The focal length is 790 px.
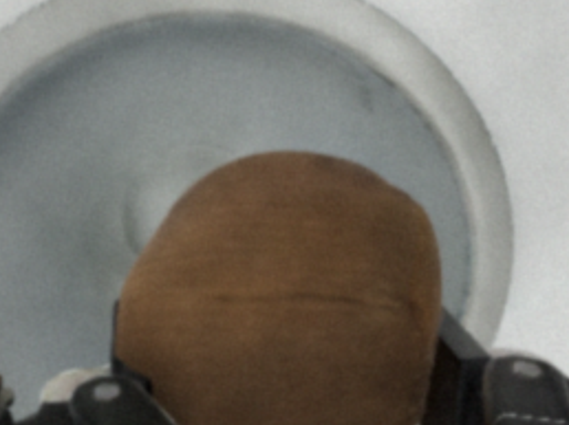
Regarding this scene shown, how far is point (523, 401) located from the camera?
121mm

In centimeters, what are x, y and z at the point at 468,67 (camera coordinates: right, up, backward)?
(4.2, 3.4, -20.1)

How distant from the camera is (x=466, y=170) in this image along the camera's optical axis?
206 mm

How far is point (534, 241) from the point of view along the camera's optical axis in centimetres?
21.9

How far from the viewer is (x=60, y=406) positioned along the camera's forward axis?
12.3 cm

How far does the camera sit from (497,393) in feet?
0.41

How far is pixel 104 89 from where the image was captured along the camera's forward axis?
0.756ft

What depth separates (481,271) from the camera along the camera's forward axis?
217mm

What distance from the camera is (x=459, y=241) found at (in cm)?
22.0

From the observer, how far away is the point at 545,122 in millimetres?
209
